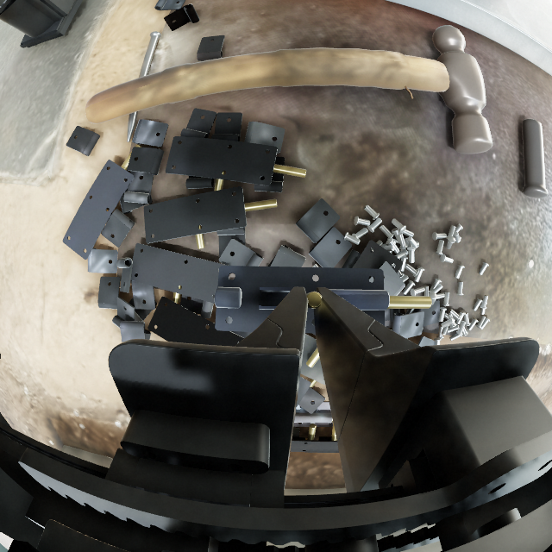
Going by depth from the camera, is the black barrel bolt @ (175, 223) the nearer one relative to the wooden handled hammer @ (286, 65)?
nope
Compute the norm of the vector from the black barrel bolt @ (175, 223) to the wooden handled hammer @ (286, 65). (in mm)
131 millimetres
Depth to the hinge keeper @ (118, 220), please. (in mm)
188 millimetres
Please report the distance between the lens and the rectangular metal plate @ (86, 233). (in mm)
183 millimetres
